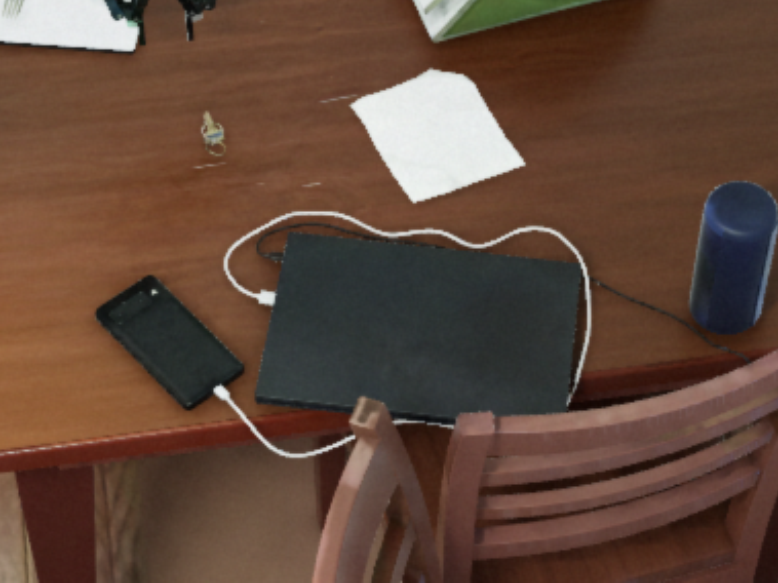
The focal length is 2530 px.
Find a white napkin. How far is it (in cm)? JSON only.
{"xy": [452, 144], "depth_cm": 292.0}
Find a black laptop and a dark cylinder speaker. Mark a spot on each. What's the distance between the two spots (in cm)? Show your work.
Black laptop: pixel (487, 356), depth ≈ 269.7 cm
Dark cylinder speaker: pixel (725, 298), depth ≈ 270.3 cm
Gap in the image plane ≈ 26.1 cm
Depth gap = 270.3 − 269.7 = 0.6 cm
Distance = √(gap in the image plane² + depth gap²) = √(26.1² + 0.6²) = 26.1 cm
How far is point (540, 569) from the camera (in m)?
2.919
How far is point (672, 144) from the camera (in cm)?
293.3
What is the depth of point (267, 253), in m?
2.795
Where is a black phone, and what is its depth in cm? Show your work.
Position in the image: (175, 350)
Opposite edges: (143, 367), (194, 316)
Size in pixels = √((194 − 143)² + (367 − 316)²) = 72 px
Actual size ≈ 8.1 cm
Depth = focal length × actual size ÷ size in pixels = 2530 × 8.1 ÷ 72 = 284.6 cm
